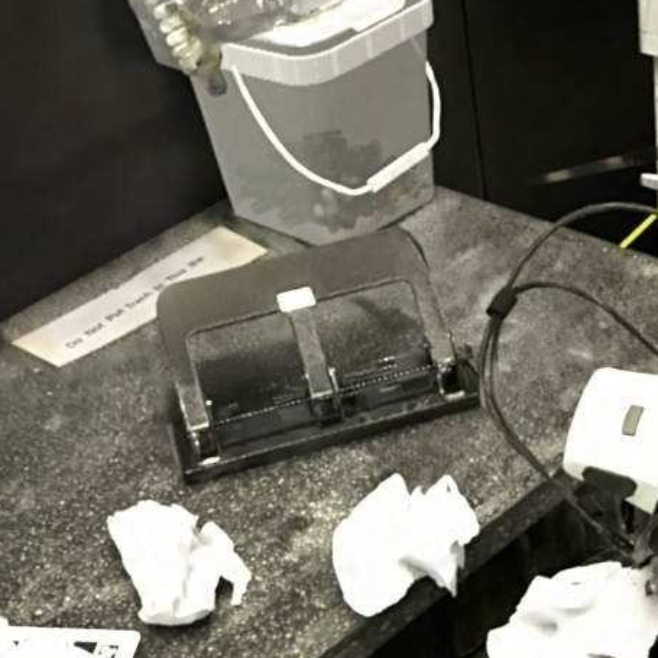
Compute the depth of the point at x=584, y=631 in camera coordinates.
A) 919 mm
B) 556 mm
A) 919 mm
Camera-to-crumpled white paper @ x=567, y=621 range?
A) 2915 mm
B) 1636 mm
C) 919 mm
C) 919 mm
Say the depth of the point at x=652, y=143.
A) 1026 mm
B) 2162 mm
C) 1489 mm
B) 2162 mm
If I'm looking through this camera, how far away is the point at x=454, y=464?
A) 1153 mm
B) 2084 mm
A) 1153 mm
The point at x=23, y=521 — depth?
A) 1714 mm
B) 1188 mm
B) 1188 mm
How far away does the point at x=561, y=639 sit from the point where this was shot?
A) 919 mm
B) 261 mm
C) 1724 mm
D) 490 mm
A) 919 mm
Tell me how far into the scene the point at x=114, y=599 sits, measured from the camera.
A) 1872 mm
B) 1085 mm
C) 3230 mm
B) 1085 mm
The point at x=210, y=570 is how far from the camera?
A) 496 mm
B) 1062 mm
C) 2277 mm
B) 1062 mm
